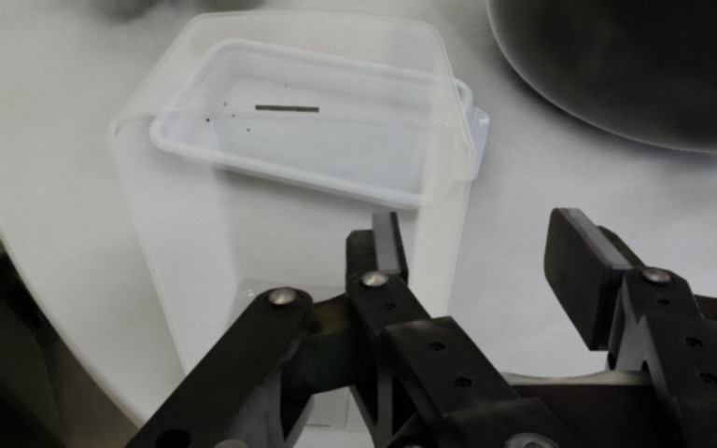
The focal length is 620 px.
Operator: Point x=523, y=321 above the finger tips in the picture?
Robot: no
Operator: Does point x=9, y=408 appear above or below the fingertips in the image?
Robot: below
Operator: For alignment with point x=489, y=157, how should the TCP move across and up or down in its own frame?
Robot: 4.4 cm to the right; 3.0 cm down
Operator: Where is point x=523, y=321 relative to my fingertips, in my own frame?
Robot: 4.3 cm to the right; 7.6 cm down; 7.4 cm forward
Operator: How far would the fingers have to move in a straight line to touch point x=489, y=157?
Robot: approximately 17.6 cm
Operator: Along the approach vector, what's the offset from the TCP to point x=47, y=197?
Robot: approximately 14.1 cm
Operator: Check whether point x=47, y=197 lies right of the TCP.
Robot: no
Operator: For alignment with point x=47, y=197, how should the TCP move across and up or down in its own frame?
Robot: 18.8 cm to the left; 4.2 cm down
